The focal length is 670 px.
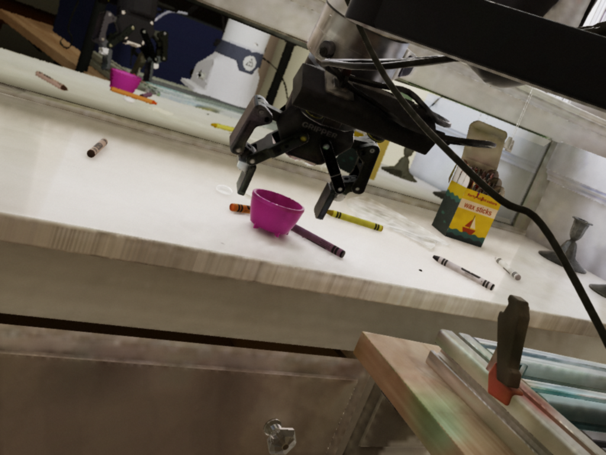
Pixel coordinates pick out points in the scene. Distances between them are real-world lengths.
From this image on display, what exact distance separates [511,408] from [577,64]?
1.153 ft

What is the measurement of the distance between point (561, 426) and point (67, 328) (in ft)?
1.957

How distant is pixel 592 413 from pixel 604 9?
1003mm

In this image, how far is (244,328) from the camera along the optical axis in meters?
0.676

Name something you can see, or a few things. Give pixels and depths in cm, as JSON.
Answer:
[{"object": "magenta cup", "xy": [279, 214], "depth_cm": 70.4}, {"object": "white tissue", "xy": [361, 208], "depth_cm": 103.7}, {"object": "candlestick", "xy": [568, 249], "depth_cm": 127.1}, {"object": "purple crayon", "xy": [302, 230], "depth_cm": 75.8}, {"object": "black crayon", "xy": [448, 263], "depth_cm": 88.2}]

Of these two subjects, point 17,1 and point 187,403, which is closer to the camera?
point 187,403

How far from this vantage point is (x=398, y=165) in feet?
4.059

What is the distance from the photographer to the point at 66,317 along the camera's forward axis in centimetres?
58.4

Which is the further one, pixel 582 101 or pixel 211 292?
pixel 211 292

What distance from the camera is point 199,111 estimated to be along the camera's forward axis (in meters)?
1.023

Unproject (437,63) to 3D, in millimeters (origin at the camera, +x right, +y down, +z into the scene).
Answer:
(87, -107, 438)

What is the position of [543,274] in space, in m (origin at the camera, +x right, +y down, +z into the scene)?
(0.397, 0.077, 1.108)

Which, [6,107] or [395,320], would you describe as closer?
[395,320]

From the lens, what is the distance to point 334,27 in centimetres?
60.2

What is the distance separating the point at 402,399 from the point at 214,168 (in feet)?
1.535

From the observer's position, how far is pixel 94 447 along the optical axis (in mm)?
617

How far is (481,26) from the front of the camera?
282 mm

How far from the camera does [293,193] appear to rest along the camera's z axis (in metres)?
0.971
